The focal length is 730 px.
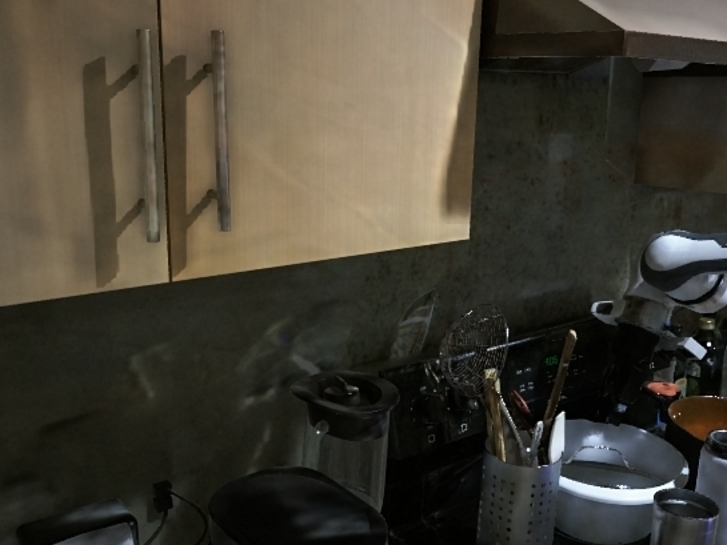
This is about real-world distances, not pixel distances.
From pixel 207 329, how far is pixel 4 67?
545 millimetres

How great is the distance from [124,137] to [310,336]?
1.914 ft

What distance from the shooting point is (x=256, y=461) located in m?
1.169

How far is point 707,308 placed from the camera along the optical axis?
1.221 metres

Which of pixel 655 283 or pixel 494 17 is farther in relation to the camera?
pixel 655 283

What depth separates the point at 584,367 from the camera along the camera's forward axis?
56.29 inches

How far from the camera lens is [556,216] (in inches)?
58.59

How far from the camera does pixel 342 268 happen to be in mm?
1196

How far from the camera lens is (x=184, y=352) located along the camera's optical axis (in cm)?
105.9

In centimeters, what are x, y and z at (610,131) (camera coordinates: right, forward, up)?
(52.3, 153.7, 29.9)

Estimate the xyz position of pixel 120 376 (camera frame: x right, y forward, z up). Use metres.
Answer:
(-0.337, 1.010, -0.144)

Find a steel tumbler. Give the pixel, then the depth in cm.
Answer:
(682,509), 98.5 cm

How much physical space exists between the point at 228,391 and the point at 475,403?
1.328 ft

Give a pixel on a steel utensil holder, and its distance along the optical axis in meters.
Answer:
(520, 477), 1.066 meters

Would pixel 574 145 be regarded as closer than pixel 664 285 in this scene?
No

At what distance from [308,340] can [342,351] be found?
7.3cm

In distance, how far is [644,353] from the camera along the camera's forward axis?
4.129 ft

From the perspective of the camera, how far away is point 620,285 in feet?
5.465

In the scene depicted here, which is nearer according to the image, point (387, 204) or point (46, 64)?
point (46, 64)

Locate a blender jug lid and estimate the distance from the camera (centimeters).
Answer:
[358, 405], 106.0 centimeters
